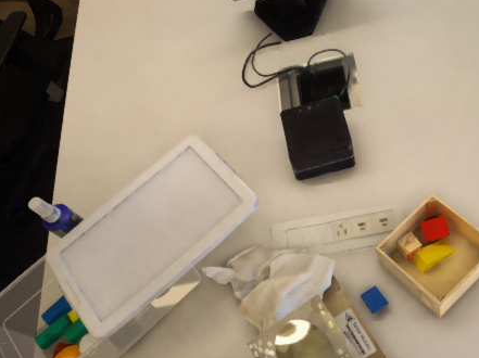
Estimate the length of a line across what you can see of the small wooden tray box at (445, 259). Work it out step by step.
Actual span ~ 13.9 cm
Edges: (404, 220), (471, 284)
Span in the image = sqrt((471 - 404)**2 + (284 - 220)**2) = 93 px
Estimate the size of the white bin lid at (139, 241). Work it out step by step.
Actual span ~ 33.6 cm
Edges: (68, 302), (230, 166)
Span in the image = sqrt((230 - 68)**2 + (302 - 166)**2) = 212 px
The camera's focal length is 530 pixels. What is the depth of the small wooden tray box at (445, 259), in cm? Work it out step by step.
Depth = focal length * actual span / span in the image = 530 * 13.9 / 93 = 79.2 cm
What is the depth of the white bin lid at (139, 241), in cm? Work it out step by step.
Depth = focal length * actual span / span in the image = 530 * 33.6 / 212 = 84.0 cm
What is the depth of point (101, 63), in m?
1.286
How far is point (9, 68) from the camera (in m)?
1.780
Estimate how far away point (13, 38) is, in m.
1.529
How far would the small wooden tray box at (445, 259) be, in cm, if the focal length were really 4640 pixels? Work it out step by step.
Depth = focal length * actual span / span in the image = 4640 * 13.9 / 93 = 693.5 cm
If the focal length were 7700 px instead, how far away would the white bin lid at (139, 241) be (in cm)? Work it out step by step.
Depth = focal length * actual span / span in the image = 7700 * 33.6 / 212 = 1220.4 cm
